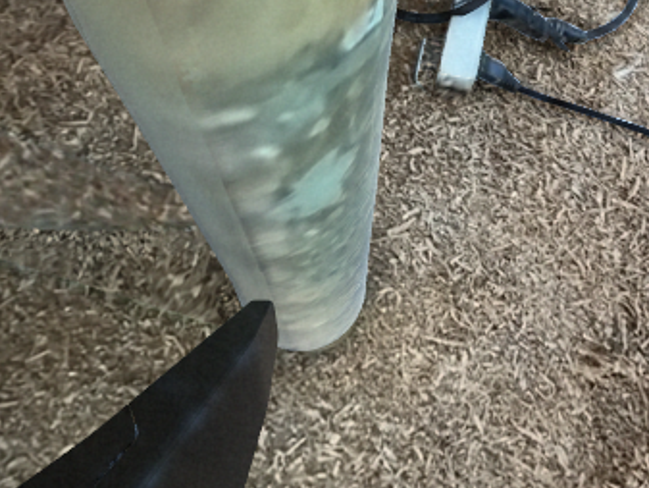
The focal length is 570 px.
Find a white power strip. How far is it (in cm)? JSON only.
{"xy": [447, 83], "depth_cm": 44.0}
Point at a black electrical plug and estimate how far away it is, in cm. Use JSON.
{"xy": [503, 6], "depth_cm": 45.3}
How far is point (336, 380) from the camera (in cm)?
38.0
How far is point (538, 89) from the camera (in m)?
0.47
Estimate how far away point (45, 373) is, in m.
0.37
